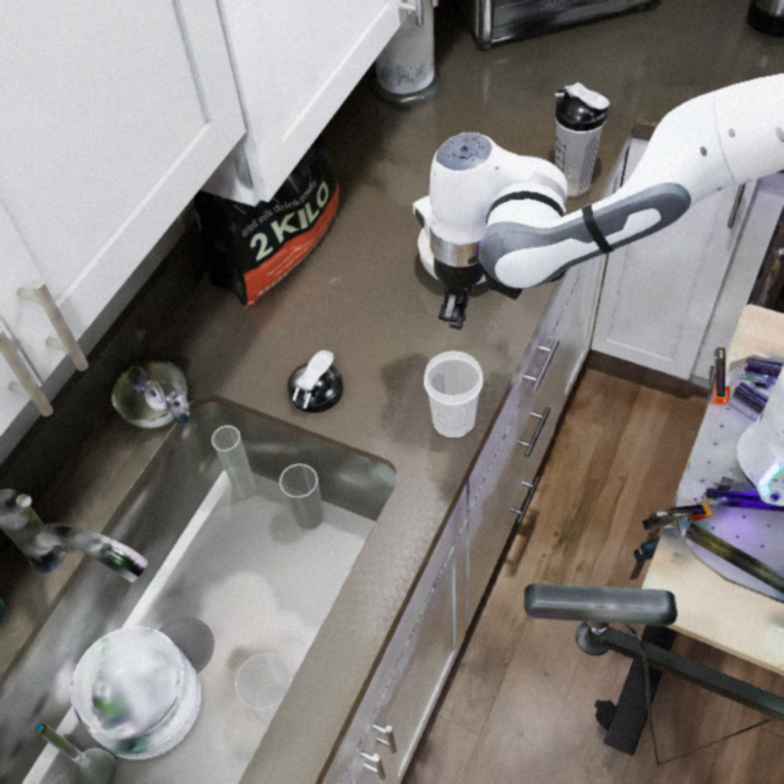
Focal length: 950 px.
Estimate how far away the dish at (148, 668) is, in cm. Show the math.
True size: about 17.3 cm
Opposite edges: (71, 682), (183, 682)
Size in pixels = 183 - 71 = 112 px
Depth = focal length * true size / size in pixels = 950 * 17.3 / 112 = 146.7 cm
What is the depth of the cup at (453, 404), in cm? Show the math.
True size: about 14.6 cm
Opposite edges: (453, 351), (453, 437)
Size in pixels = 437 - 351 = 86 px
Depth = focal length * true size / size in pixels = 950 * 14.6 / 86 = 161.3 cm
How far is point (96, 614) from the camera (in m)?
1.58
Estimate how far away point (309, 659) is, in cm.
137.6
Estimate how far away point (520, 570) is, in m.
2.43
